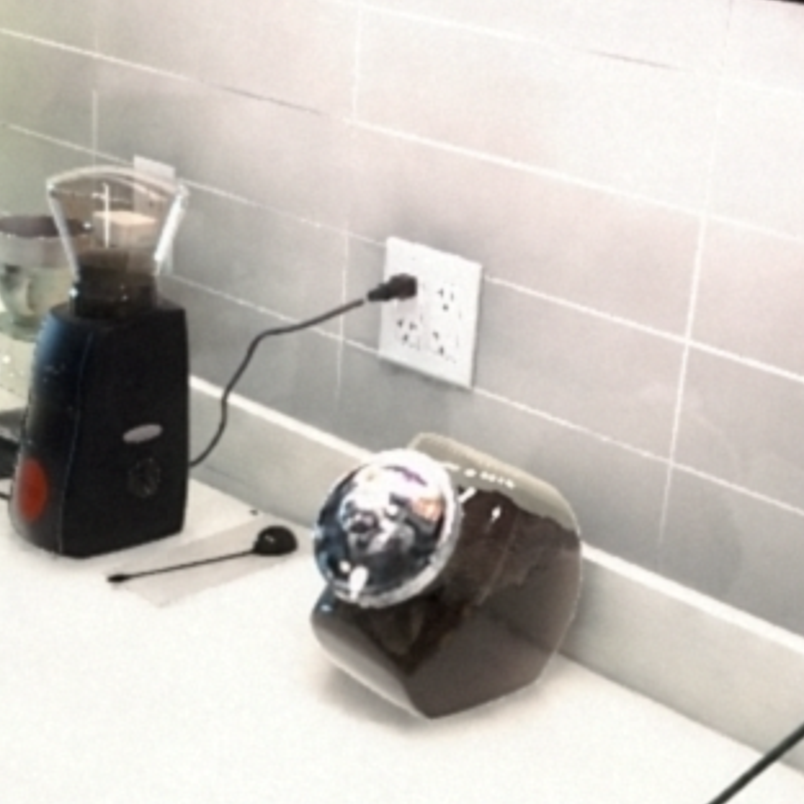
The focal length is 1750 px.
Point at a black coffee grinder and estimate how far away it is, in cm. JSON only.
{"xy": [124, 452], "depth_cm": 163.4}
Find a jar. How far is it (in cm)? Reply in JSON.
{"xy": [400, 550], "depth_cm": 136.1}
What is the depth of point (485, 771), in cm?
135.4
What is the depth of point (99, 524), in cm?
164.2
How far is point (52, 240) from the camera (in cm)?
177.2
